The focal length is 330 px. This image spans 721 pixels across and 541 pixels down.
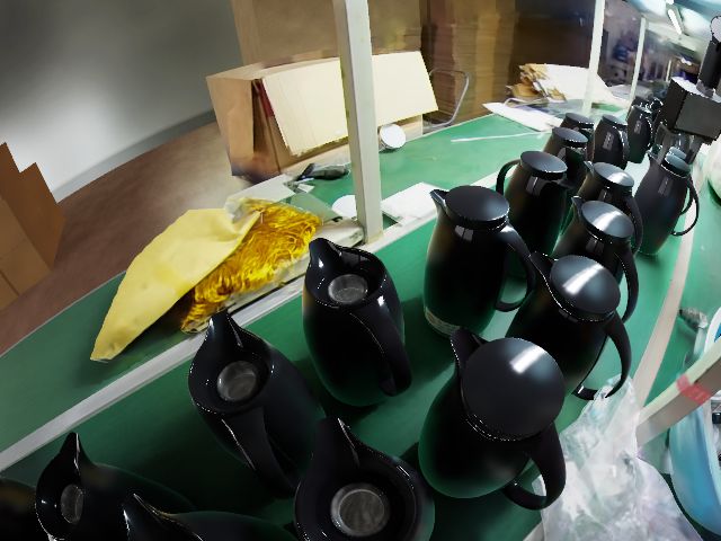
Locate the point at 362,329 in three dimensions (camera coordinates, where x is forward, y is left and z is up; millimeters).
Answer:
(301, -2, -55)

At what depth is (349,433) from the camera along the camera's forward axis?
0.206 meters

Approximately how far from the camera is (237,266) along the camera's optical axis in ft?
1.741

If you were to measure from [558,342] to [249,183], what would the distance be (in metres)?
1.009

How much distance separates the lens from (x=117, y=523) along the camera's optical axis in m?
0.168

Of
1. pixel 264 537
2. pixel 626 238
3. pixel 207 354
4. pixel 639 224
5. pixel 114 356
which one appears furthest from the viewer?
pixel 114 356

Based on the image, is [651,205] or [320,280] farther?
[651,205]

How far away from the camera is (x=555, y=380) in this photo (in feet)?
0.642

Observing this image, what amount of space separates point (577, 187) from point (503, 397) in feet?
1.832

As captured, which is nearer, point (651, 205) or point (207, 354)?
point (207, 354)

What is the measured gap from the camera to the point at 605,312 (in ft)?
0.772

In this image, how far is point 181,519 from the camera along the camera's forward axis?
0.161 m

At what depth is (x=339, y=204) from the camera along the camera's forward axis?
70.1 centimetres

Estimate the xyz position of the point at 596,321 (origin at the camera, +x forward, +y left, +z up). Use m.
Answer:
(0.243, -0.214, -0.047)

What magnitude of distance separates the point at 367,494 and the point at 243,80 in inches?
32.86

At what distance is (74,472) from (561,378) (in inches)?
16.80

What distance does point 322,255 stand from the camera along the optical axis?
0.353 m
